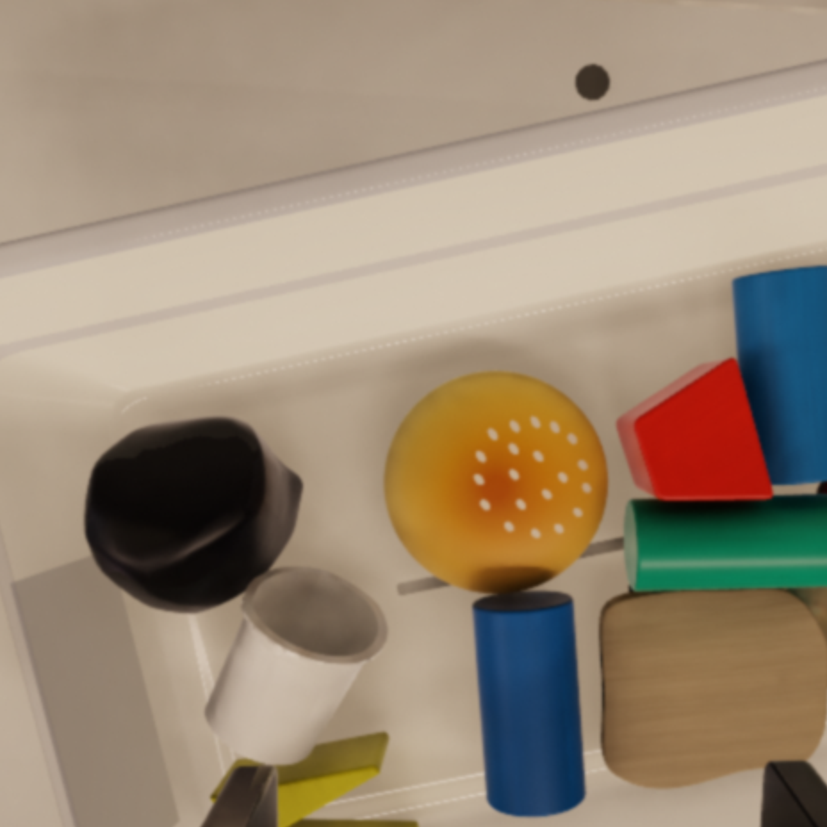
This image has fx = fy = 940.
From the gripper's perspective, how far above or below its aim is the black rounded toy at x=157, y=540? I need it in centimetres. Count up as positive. 2.7
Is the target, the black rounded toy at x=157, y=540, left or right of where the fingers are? left
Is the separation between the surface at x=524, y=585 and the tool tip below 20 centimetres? Yes.
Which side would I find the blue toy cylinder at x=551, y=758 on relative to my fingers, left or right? right
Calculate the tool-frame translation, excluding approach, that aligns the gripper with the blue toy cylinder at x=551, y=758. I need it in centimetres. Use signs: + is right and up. 1.4, -4.2
